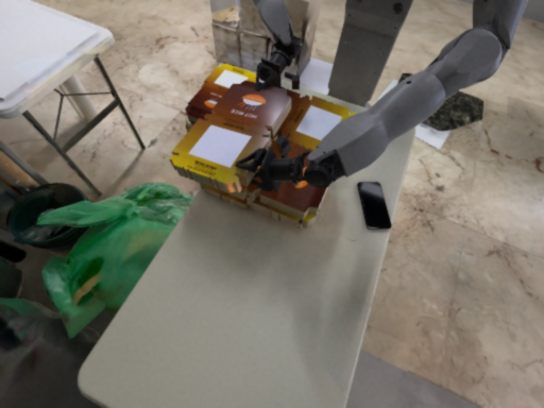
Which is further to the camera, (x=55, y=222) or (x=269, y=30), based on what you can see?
(x=55, y=222)

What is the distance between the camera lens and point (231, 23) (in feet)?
7.01

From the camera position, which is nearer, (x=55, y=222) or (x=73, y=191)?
(x=55, y=222)

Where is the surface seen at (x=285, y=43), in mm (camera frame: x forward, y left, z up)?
(966, -43, 523)

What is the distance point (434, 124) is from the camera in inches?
84.92

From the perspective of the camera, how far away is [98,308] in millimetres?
1086

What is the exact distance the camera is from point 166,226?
118.8 centimetres

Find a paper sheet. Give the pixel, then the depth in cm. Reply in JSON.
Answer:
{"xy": [438, 142], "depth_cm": 211.6}

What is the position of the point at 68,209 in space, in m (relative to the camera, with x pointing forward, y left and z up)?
(1.163, 0.796, -0.023)

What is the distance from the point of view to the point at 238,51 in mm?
2309

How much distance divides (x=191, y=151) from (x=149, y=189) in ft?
2.13

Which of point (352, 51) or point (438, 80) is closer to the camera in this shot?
point (438, 80)

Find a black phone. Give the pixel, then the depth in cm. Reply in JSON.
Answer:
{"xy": [373, 218], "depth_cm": 92.8}

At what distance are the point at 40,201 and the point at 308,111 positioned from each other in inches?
52.91

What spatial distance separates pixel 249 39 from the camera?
7.214ft

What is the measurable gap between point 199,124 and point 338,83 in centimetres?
63.1

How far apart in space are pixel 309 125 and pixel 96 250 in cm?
92.4

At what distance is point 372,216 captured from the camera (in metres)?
0.93

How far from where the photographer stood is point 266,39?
214.7 centimetres
